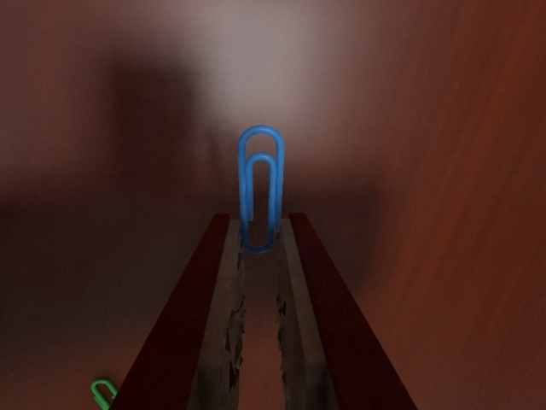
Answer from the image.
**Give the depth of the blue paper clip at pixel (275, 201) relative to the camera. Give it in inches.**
2.3

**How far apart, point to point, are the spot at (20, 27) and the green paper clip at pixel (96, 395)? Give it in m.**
0.114

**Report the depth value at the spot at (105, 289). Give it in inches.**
4.0

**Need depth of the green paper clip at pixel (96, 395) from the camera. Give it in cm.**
11.2

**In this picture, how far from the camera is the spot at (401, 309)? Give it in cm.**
12.7

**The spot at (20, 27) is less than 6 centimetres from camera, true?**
No.

